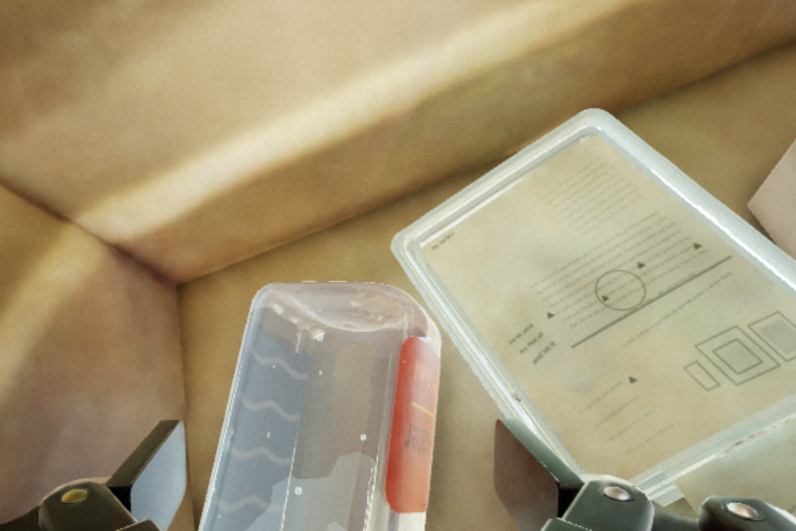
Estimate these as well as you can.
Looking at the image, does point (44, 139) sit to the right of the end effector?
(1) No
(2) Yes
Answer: 1
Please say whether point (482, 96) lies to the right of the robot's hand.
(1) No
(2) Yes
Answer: 2
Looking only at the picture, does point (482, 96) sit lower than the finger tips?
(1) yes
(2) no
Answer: 2
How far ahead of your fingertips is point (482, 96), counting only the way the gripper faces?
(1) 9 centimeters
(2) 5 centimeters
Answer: 2
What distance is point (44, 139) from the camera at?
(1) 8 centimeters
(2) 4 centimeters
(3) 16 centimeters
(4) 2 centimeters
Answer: 3
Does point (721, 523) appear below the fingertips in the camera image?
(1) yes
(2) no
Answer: 1
